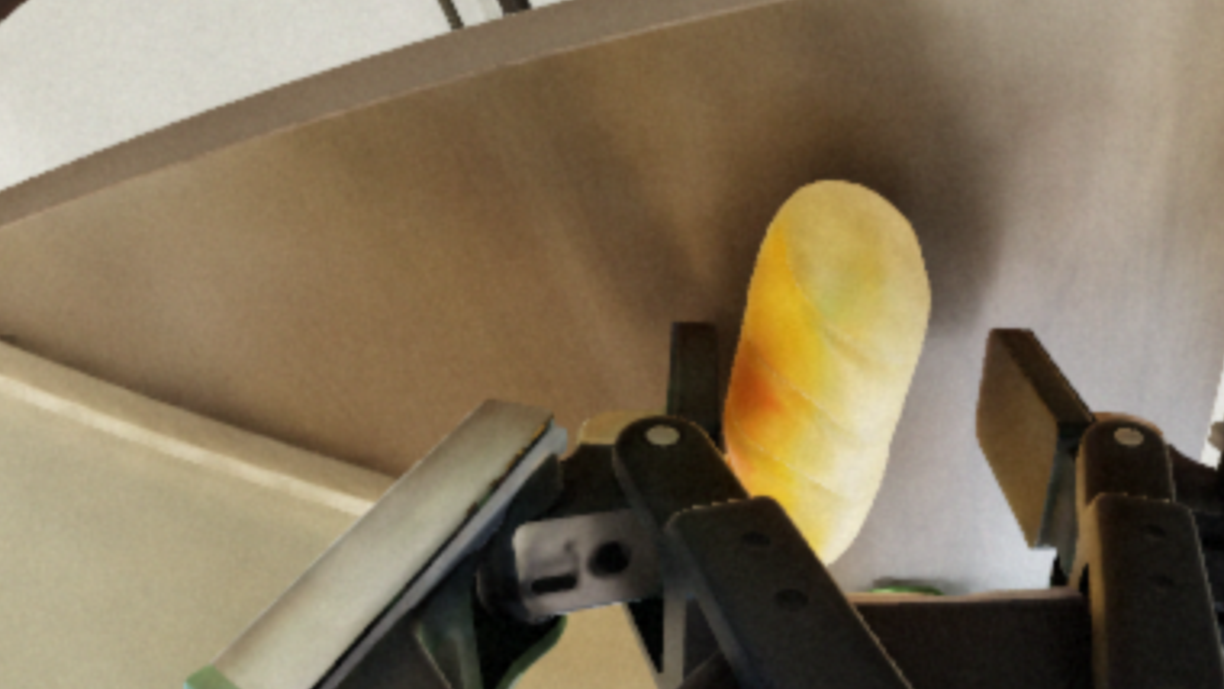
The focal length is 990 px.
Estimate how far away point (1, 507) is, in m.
0.166
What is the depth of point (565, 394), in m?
0.194
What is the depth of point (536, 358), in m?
0.186
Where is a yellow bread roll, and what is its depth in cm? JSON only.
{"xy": [781, 404], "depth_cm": 15.9}
